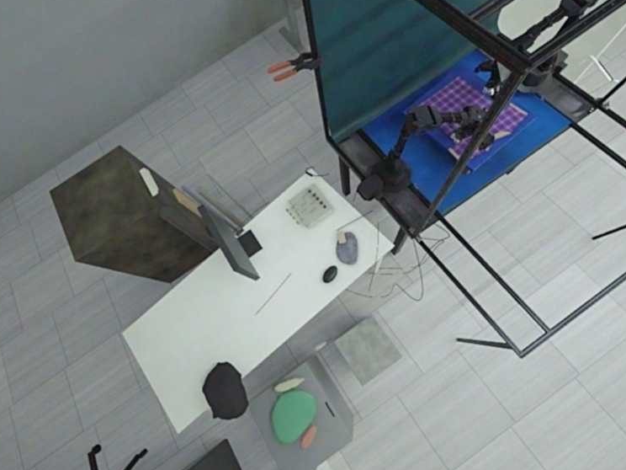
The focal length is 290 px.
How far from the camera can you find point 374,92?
5.182ft

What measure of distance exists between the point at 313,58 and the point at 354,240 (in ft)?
2.745

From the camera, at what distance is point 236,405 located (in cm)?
129.9

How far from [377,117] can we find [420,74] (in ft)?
1.117

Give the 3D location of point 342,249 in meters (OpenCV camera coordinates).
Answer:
(0.152, 0.075, 1.504)

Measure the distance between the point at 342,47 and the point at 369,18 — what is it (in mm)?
144

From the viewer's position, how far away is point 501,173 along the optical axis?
1500mm

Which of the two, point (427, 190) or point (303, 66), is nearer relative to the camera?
point (303, 66)

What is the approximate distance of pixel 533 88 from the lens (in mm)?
1574

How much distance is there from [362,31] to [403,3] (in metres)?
0.207

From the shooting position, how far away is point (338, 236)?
1.513 meters

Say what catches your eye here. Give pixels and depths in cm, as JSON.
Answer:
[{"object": "board", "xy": [480, 159], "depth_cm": 143.5}, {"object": "box", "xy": [310, 204], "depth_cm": 159.1}]

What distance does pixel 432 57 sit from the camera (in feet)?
5.363

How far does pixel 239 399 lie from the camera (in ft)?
4.297

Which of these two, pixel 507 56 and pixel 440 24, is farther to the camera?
pixel 440 24

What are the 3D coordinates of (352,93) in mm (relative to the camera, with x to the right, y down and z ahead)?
(201, -719, 1488)

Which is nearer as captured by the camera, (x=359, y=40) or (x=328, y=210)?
(x=359, y=40)

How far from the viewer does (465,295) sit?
1.336 m
